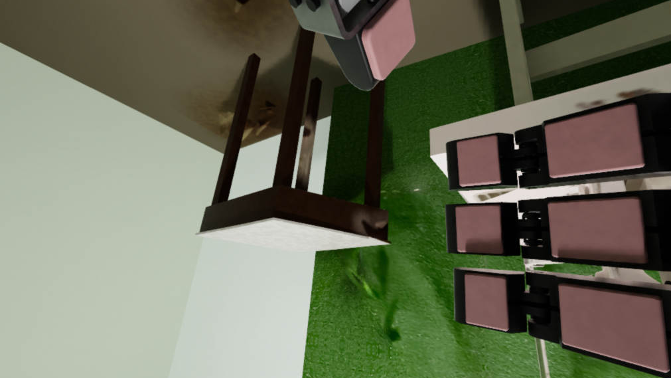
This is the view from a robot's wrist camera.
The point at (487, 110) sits 994 millimeters from the camera.
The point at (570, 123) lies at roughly 124 millimeters from the camera.
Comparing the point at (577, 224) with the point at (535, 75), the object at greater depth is the point at (535, 75).
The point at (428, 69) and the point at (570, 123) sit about 1166 millimeters from each other.
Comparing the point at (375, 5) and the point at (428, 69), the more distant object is the point at (428, 69).
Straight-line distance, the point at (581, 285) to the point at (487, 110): 1011 millimeters.
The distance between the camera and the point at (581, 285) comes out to 117 millimeters.
